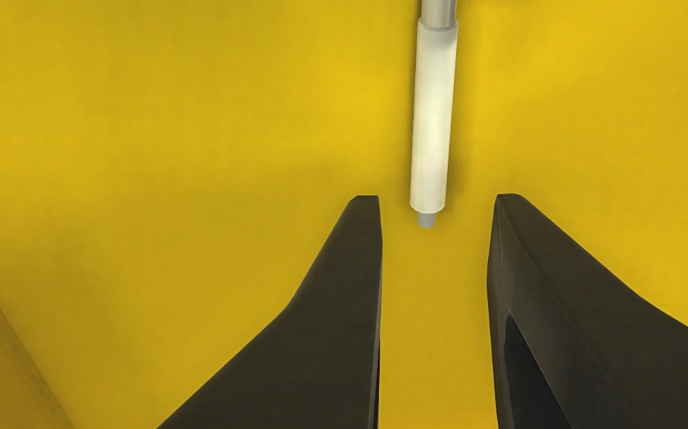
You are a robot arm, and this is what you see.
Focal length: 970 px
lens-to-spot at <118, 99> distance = 129mm
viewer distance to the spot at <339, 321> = 79mm
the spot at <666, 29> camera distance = 121mm
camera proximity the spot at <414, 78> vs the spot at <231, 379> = the spot at <231, 379>
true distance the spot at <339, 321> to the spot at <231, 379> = 13mm
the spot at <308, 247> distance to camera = 145mm
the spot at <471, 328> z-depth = 155mm
